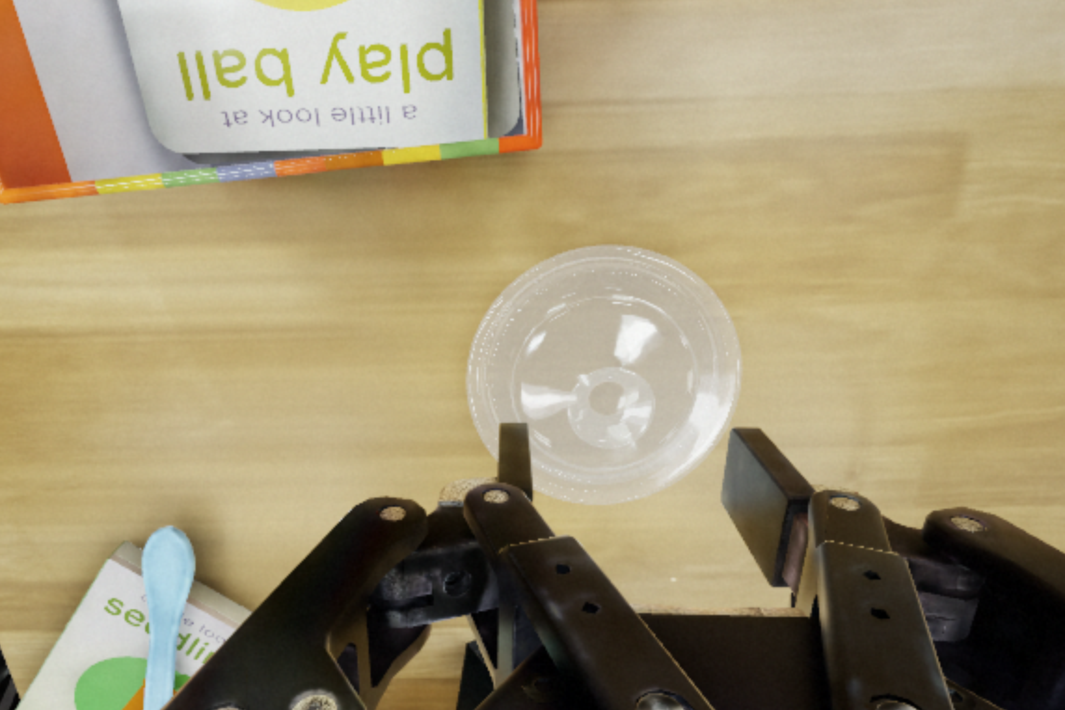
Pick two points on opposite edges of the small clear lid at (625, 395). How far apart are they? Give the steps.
Physical span ~ 9.2 cm
Edge pixels: (512, 282), (696, 466)
Apparent span = sqrt((696 - 512)**2 + (466 - 282)**2) = 260 px
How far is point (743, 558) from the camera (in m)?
0.262
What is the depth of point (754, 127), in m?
0.205
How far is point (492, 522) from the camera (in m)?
0.112
